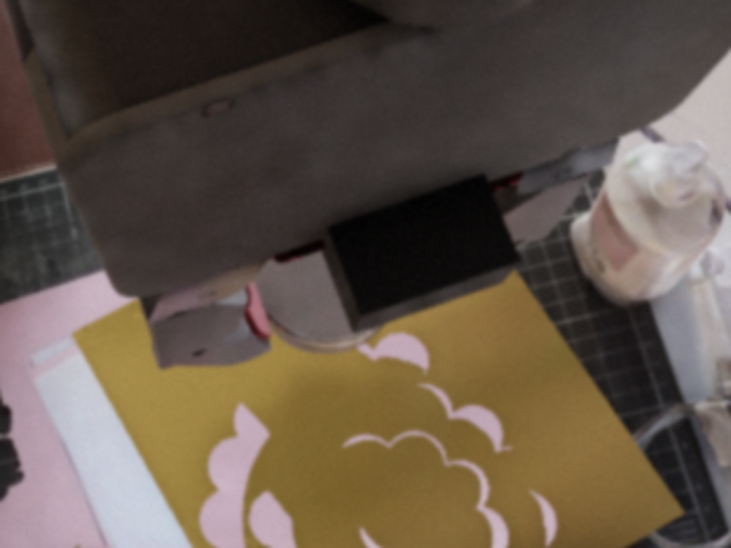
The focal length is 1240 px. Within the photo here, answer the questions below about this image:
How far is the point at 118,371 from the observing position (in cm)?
58.9

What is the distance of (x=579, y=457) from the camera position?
0.594 meters

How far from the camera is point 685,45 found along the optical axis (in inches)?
10.26

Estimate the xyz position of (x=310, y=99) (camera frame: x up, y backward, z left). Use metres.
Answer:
(0.029, -0.208, 0.009)

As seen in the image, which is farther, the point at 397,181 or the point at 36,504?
the point at 36,504

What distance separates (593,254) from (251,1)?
1.376 ft

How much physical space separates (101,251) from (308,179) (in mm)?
44

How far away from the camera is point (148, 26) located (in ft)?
0.635

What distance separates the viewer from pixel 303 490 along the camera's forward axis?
0.579m

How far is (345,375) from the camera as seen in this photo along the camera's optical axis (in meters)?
0.597

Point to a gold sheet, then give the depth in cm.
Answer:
(582,446), 59.5 cm

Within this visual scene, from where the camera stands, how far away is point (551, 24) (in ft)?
0.715

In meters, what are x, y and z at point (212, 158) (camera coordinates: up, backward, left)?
(0.020, -0.217, 0.027)

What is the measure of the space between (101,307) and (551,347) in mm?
219

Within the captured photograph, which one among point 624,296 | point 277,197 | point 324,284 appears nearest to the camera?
point 277,197

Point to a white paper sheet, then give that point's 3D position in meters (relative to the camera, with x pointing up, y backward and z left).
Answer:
[85, 406], at (-0.064, -0.584, 0.134)

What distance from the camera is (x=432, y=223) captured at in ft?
0.970

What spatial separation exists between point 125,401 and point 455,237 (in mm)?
327

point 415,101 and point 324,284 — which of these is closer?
point 415,101
